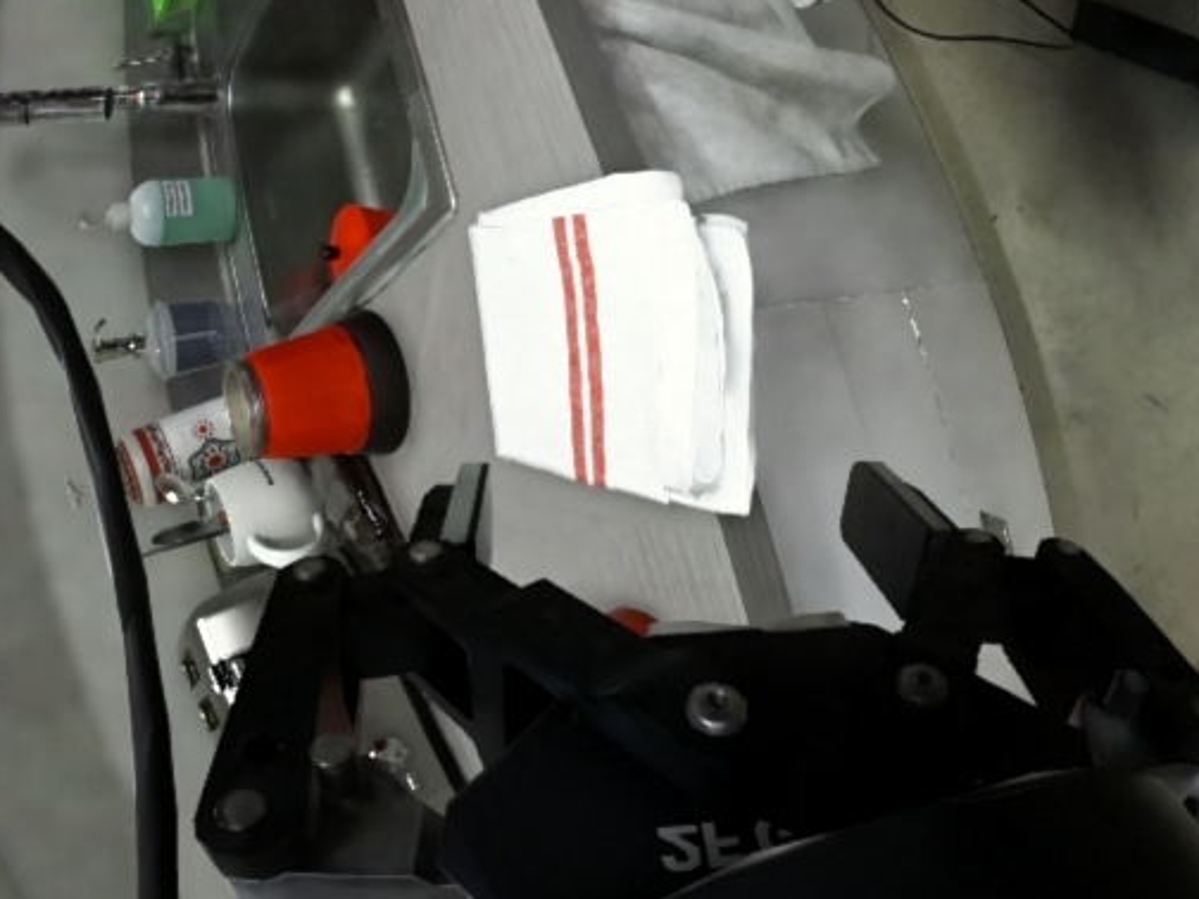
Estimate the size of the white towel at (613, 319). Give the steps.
Actual size ≈ 15.7 cm
Opposite edges: (607, 176), (621, 489)
Apparent size = √((621 − 607)² + (489 − 176)²) = 313 px
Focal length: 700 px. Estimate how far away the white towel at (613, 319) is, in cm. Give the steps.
Distance = focal length × actual size / apparent size = 700 × 15.7 / 313 = 35.1 cm
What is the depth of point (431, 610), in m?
0.100
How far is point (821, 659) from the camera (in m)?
0.089
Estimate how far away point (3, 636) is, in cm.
57.3
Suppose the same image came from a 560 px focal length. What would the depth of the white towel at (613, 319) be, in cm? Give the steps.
Distance = focal length × actual size / apparent size = 560 × 15.7 / 313 = 28.1 cm
